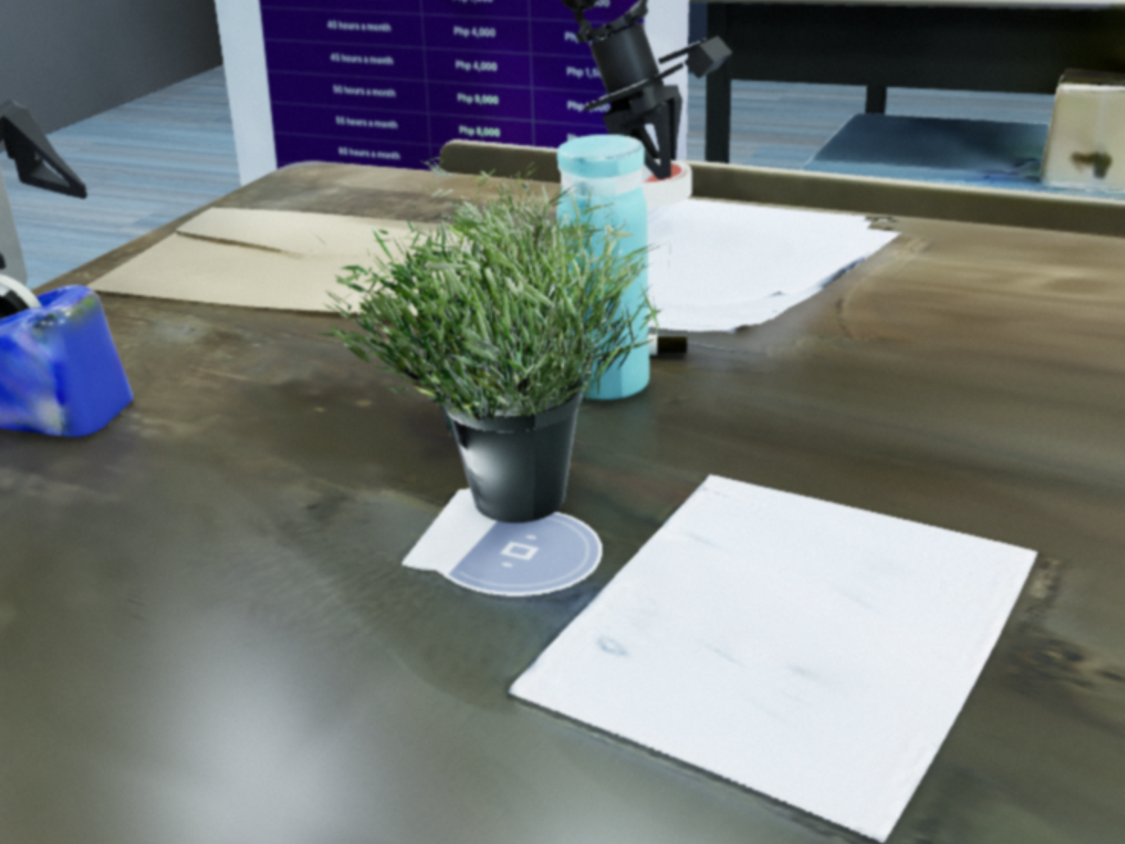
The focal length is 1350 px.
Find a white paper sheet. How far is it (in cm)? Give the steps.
Pixel: (708, 633)
Edges: (627, 564), (965, 699)
Apparent span = √((965 − 627)² + (699 − 564)²) = 364 px
Physical span ≈ 22.3 cm
Distance = focal length × physical span / apparent span = 1350 × 22.3 / 364 = 82.7 cm
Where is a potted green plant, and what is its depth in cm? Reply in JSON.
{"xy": [528, 424], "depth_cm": 87.1}
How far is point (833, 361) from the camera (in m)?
1.109
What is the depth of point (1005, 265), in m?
1.255
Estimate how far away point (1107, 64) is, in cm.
225.4
